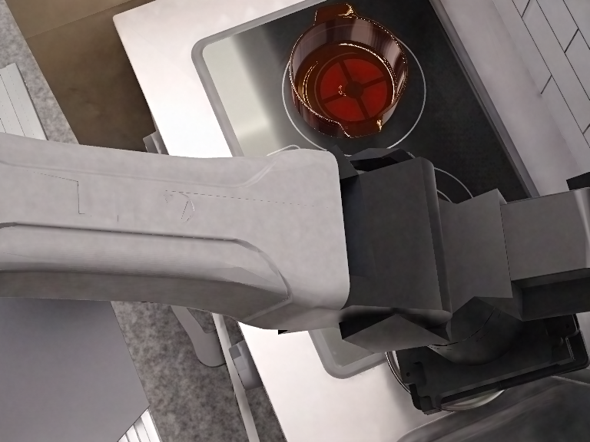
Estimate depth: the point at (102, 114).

~102.6 cm

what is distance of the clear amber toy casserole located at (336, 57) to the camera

~82.0 cm

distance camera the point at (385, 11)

~83.4 cm

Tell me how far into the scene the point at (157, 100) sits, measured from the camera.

~81.5 cm

